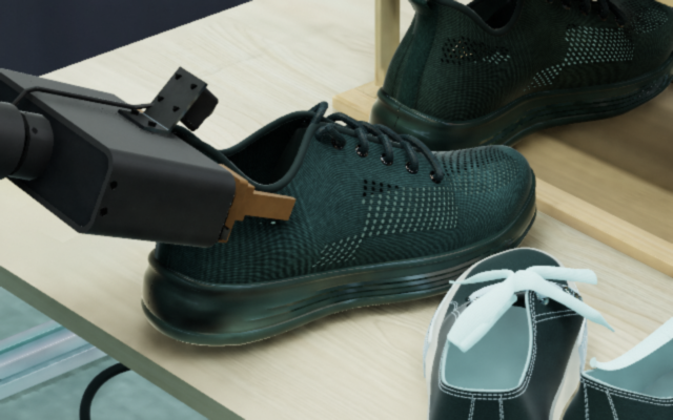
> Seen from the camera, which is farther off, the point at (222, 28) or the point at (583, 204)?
The point at (222, 28), by depth.
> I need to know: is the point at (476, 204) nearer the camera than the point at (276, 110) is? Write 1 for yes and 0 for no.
1
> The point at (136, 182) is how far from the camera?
Its depth is about 1.2 metres.
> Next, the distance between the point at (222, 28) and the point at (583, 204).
~0.4 metres
